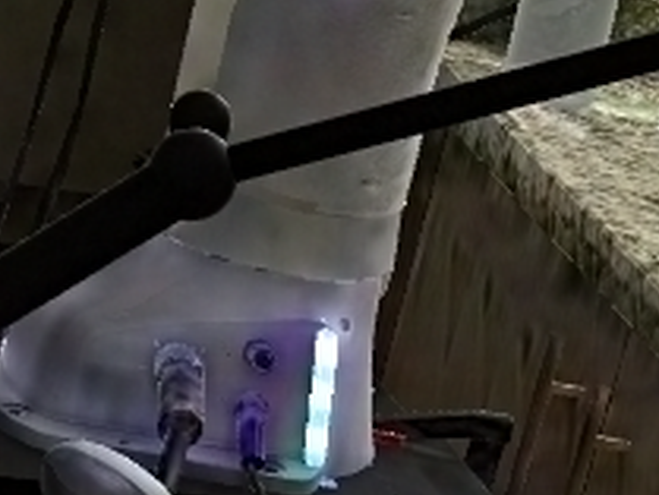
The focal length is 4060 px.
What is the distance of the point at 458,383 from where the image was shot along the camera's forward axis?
2765 mm

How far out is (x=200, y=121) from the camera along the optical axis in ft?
4.88

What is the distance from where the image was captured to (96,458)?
1.94 meters

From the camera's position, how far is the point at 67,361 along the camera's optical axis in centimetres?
206.0

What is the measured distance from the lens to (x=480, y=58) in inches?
111.38

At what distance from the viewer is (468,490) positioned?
89.80 inches

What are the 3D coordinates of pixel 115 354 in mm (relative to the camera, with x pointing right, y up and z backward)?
(-109, -54, -2061)

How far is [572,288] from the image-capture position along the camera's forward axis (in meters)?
2.60

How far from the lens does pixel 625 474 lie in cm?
247.4

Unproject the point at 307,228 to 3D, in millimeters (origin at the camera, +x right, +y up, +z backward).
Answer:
(-11, 10, -2066)

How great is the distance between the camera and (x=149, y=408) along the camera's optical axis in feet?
6.80
